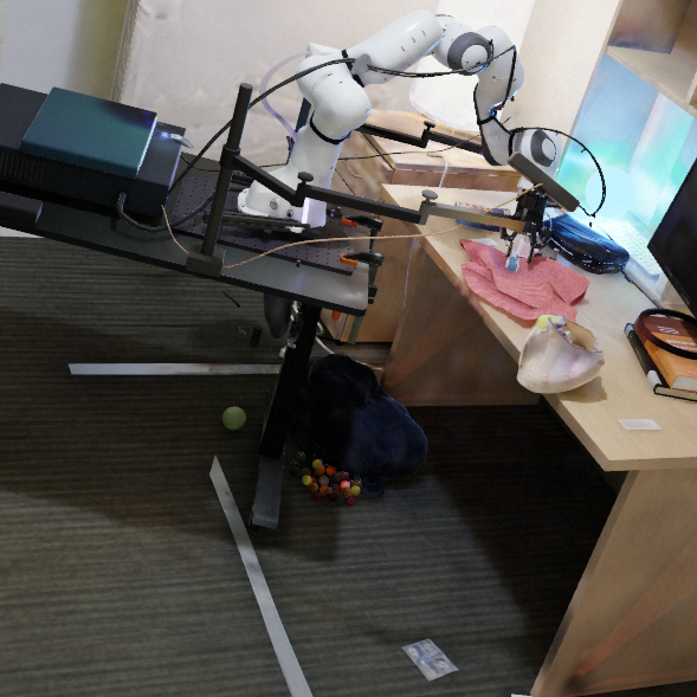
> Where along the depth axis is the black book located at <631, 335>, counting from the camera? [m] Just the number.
3.20
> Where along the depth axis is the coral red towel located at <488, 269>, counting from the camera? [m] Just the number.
3.26
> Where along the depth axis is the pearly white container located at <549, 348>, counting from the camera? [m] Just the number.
2.87
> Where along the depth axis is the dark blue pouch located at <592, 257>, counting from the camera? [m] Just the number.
3.50
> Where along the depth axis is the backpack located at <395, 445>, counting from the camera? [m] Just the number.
3.68
